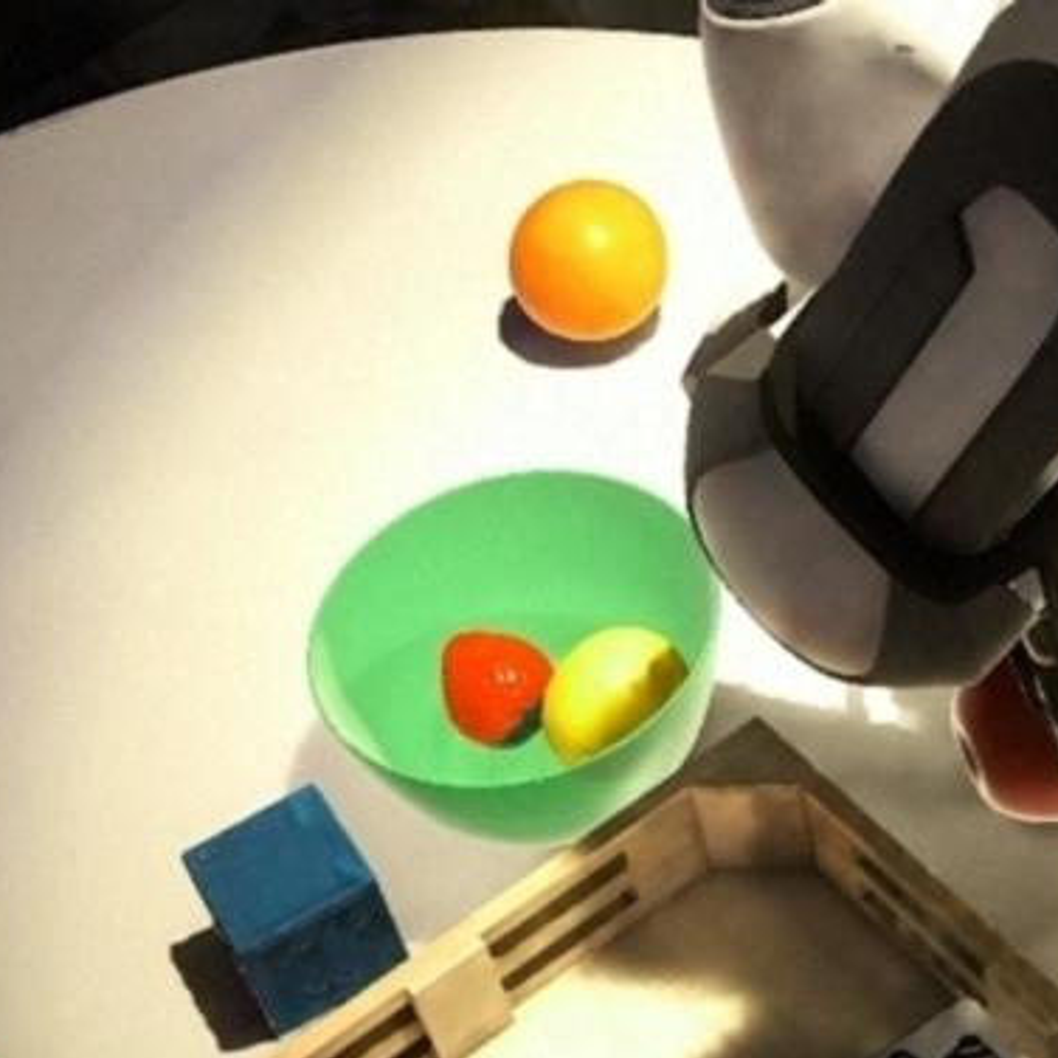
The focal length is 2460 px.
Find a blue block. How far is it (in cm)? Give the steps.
Location: (282, 913)
Edges: (228, 947), (369, 866)
Size in the image = √((369 - 228)² + (947 - 866)²) = 163 px
Actual size ≈ 5.5 cm
Distance from the camera = focal length · actual size / size in the image = 2460 · 5.5 / 163 = 83.0 cm
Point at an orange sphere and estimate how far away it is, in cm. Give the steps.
Location: (612, 274)
Edges: (509, 260), (669, 260)
Size in the image = 669 - 509 = 160 px
Actual size ≈ 7.0 cm
Distance from the camera = focal length · actual size / size in the image = 2460 · 7.0 / 160 = 107.6 cm
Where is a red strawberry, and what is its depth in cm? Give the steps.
Location: (505, 704)
Edges: (498, 633), (498, 747)
Size in the image = 747 - 633 = 114 px
Actual size ≈ 4.3 cm
Distance from the camera = focal length · actual size / size in the image = 2460 · 4.3 / 114 = 92.8 cm
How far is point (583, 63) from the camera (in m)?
1.260
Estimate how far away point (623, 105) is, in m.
1.231
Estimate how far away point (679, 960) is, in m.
0.874
